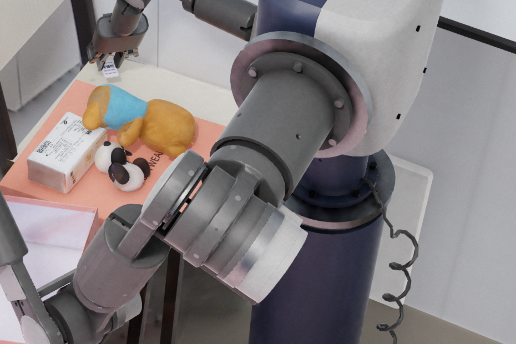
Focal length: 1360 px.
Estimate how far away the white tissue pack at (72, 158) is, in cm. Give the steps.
True size ≈ 9.3 cm
Edges: (46, 136), (87, 170)
Size in the image = √((87 - 46)² + (170 - 136)²) = 53 px
Depth = focal length × true size / size in the image = 1360 × 9.3 / 53 = 238.6 cm
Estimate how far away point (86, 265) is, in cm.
160.1
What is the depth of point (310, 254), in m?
1.92
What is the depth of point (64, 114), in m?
2.43
